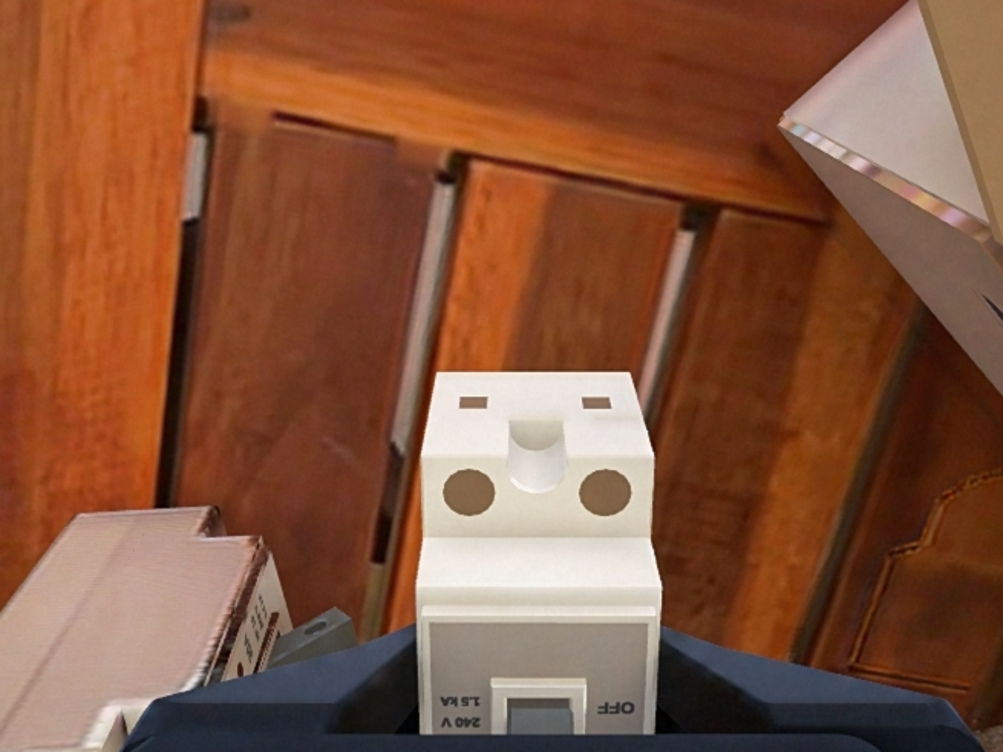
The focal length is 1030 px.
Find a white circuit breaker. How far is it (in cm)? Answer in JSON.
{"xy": [504, 547], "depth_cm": 15.2}
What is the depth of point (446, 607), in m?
0.143
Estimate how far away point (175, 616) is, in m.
0.192
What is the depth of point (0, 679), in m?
0.178
